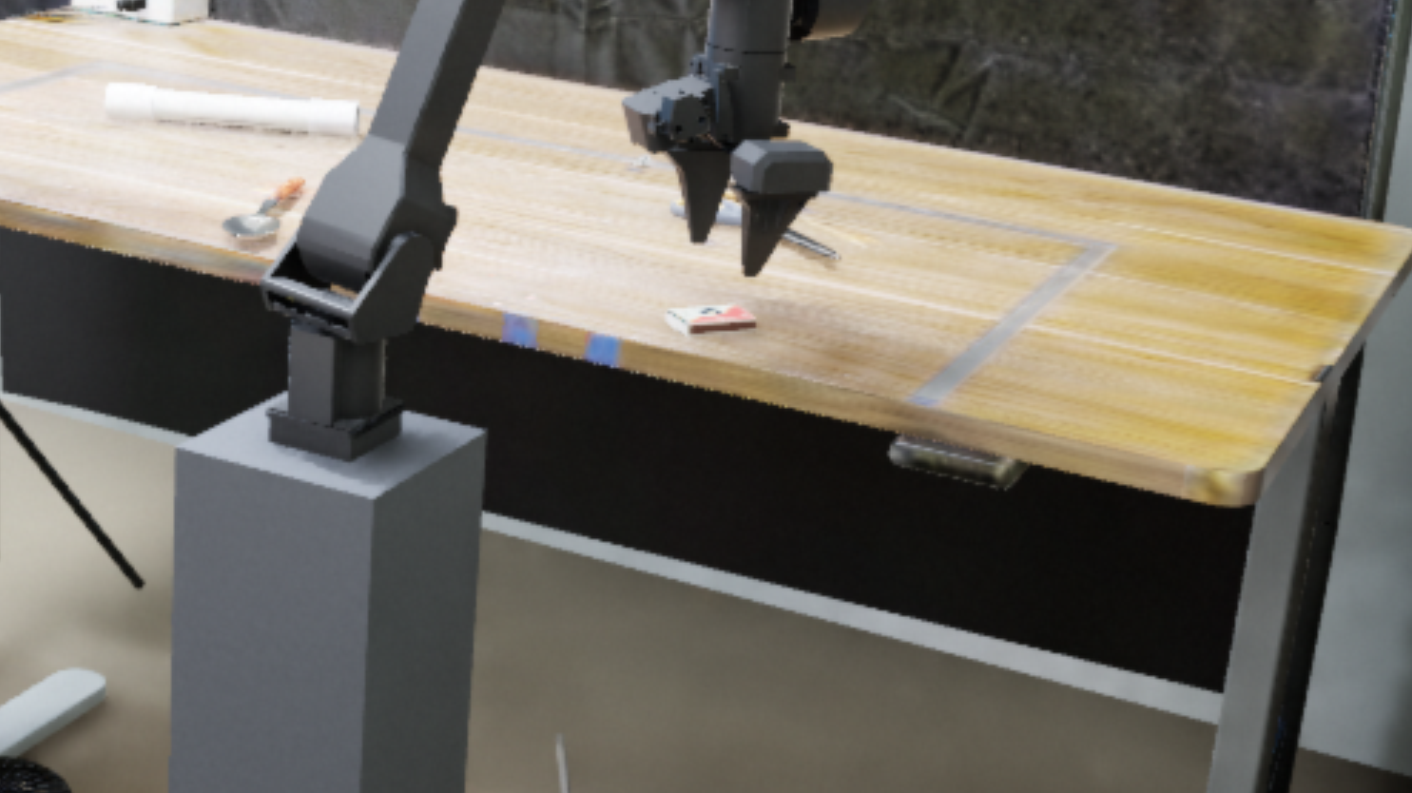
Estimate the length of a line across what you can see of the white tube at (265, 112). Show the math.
Actual size ≈ 23.5 cm
Edge pixels: (106, 100), (359, 120)
Size in the image = √((359 - 106)² + (120 - 100)²) = 254 px
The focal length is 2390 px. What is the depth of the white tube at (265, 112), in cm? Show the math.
Distance from the camera = focal length × actual size / size in the image = 2390 × 23.5 / 254 = 221.1 cm
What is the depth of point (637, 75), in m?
2.479
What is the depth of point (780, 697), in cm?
312.0
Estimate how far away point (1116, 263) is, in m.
1.972
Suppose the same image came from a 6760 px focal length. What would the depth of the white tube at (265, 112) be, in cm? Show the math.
Distance from the camera = focal length × actual size / size in the image = 6760 × 23.5 / 254 = 625.4 cm
